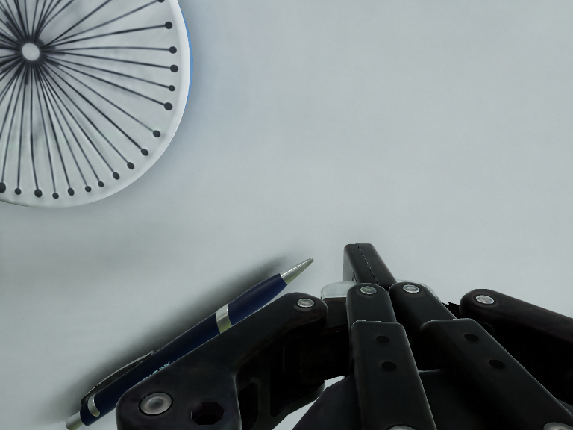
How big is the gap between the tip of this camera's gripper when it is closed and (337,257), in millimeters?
39

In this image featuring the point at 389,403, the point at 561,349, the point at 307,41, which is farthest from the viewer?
the point at 307,41

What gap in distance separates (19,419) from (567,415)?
9.67 inches

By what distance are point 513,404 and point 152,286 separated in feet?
0.543

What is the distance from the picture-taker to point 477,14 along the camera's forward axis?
181mm

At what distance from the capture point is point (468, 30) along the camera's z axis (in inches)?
7.19

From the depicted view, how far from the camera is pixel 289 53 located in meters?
0.181

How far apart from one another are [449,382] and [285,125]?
125 mm

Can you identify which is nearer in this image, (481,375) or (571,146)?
(481,375)

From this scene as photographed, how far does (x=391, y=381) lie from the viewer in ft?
0.271

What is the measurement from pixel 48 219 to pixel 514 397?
18.7 cm

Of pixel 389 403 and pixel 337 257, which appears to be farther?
pixel 337 257

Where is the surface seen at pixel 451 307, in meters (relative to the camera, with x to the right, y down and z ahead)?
(0.049, 0.027, 0.134)

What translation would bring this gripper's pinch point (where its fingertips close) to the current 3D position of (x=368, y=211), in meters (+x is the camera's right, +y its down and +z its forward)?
(0.010, -0.022, 0.032)

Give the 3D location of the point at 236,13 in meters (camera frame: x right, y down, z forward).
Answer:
(-0.019, -0.078, 0.175)

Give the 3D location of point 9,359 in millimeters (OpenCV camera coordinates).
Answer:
(-133, 69, 215)

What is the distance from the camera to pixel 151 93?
0.494 ft

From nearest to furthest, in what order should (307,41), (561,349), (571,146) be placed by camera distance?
1. (561,349)
2. (307,41)
3. (571,146)

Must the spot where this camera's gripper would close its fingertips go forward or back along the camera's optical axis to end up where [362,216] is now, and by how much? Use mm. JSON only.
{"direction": "forward", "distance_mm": 33}

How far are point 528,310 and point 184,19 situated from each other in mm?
151

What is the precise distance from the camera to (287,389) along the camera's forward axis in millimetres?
121

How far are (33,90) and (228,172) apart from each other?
0.078 m

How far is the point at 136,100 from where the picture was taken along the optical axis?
15.1cm

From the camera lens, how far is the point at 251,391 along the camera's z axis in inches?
4.12

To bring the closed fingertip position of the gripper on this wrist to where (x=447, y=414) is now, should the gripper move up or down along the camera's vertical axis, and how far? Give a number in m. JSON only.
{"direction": "down", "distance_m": 0.017}

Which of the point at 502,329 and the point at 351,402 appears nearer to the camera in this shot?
the point at 351,402

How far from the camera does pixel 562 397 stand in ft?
0.351
